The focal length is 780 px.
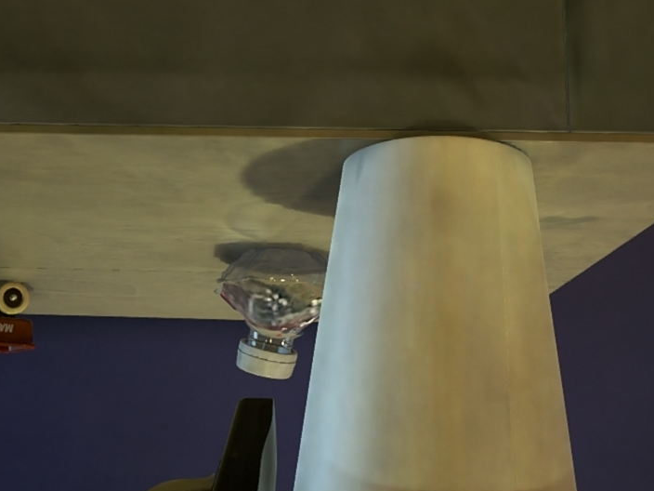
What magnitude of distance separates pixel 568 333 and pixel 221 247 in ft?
1.245

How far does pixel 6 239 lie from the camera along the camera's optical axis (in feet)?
1.238

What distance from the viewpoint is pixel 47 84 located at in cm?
23.4

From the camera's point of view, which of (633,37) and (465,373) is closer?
(465,373)

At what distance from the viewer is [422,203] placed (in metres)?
0.213

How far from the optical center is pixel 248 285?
35.6 centimetres

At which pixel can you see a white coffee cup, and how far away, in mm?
(456, 303), 203 mm

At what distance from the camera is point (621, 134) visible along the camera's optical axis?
22.3 centimetres

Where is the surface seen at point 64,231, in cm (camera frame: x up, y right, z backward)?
(0.7, -11.9, -35.6)

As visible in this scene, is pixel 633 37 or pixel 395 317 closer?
pixel 395 317

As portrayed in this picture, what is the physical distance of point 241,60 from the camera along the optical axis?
0.764 feet

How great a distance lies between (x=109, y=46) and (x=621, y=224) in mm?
205

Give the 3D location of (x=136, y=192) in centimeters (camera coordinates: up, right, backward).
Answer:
(1.9, -7.1, -29.0)

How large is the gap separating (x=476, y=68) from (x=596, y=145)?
0.041 m

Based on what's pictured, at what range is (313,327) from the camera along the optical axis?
0.671 m

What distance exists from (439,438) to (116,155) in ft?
0.438

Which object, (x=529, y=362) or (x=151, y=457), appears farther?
(x=151, y=457)

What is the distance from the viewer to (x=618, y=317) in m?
0.653
